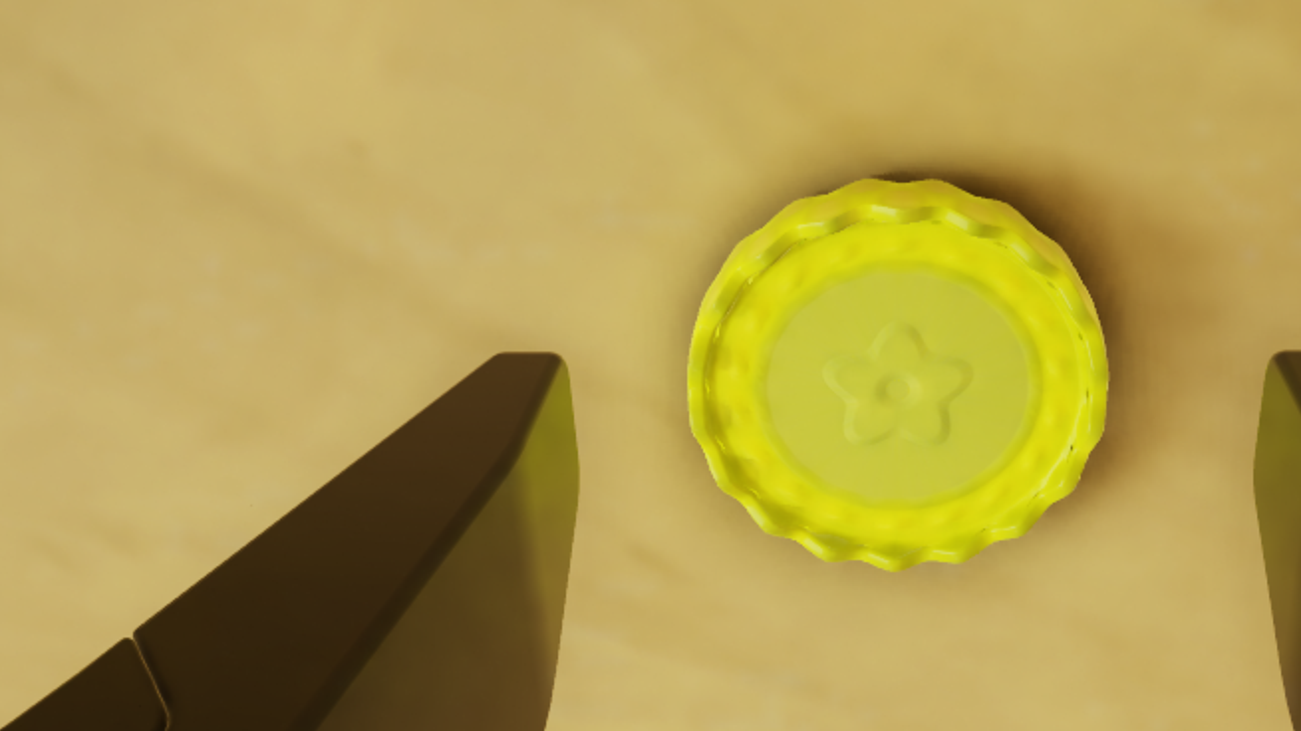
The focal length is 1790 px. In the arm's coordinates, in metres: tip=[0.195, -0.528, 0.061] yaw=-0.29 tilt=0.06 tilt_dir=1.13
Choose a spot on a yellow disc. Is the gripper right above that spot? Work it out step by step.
Yellow disc: at (851, 402)
Going straight down, the gripper lands at: (909, 260)
Error right in the picture ≈ -0.005 m
Error up in the picture ≈ -0.012 m
Picture right, in the arm's axes = (cos(yaw), sin(yaw)) = (cos(-0.29), sin(-0.29)) = (0.958, -0.286)
Picture up, in the arm's axes = (-sin(yaw), cos(yaw)) = (0.286, 0.958)
Move = error right · picture right + error up · picture up = -0.005 · (0.958, -0.286) + (-0.012) · (0.286, 0.958) = (-0.008, -0.010) m
New position = tip + move = (0.195, -0.528) + (-0.008, -0.010) = (0.187, -0.538) m
Distance to move = √((-0.008)² + (-0.010)²) = 0.013 m
Lined up (within 0.02 m)? 0.013 < 0.02, so yes
